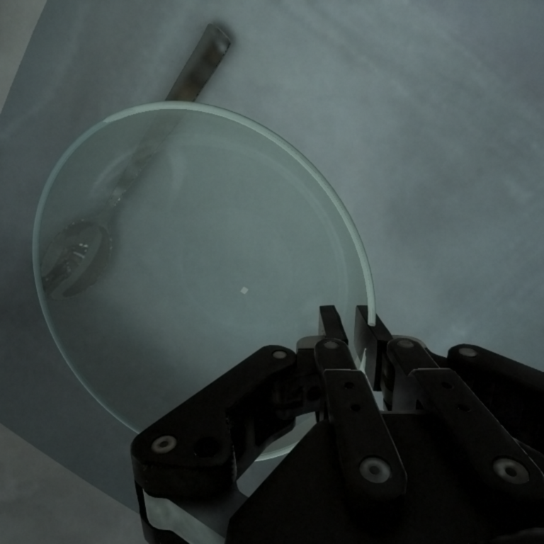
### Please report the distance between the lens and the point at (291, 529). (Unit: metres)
Estimated at 0.063 metres.

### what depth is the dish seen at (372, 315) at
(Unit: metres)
It's 0.142 metres away.

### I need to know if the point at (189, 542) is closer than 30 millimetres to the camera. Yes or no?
No

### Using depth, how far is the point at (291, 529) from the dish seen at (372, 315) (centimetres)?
About 9.1 centimetres apart.

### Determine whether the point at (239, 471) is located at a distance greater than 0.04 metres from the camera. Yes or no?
Yes

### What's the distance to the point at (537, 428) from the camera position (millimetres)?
I'd say 101 millimetres.

